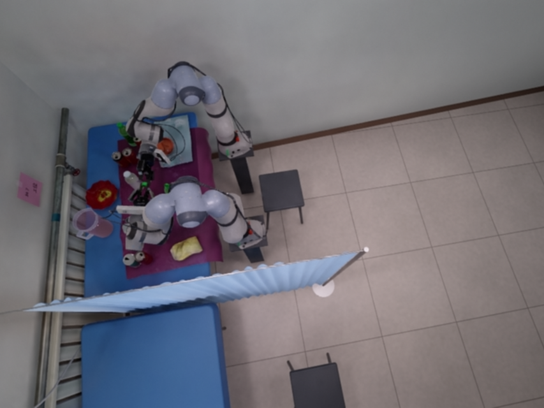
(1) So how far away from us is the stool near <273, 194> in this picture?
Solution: About 2.33 m.
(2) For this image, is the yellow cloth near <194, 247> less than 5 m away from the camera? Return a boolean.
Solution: True
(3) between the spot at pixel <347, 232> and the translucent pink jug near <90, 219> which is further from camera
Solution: The spot at pixel <347, 232>.
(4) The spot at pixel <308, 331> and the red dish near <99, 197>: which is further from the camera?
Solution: The spot at pixel <308, 331>, it's more distant.
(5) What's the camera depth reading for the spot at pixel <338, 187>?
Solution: 2.81 m or so.
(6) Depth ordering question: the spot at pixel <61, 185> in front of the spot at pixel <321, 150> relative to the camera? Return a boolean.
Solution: True
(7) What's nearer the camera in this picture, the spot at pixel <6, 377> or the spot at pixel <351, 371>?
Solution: the spot at pixel <6, 377>
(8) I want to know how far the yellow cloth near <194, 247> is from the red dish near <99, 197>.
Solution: About 0.71 m.
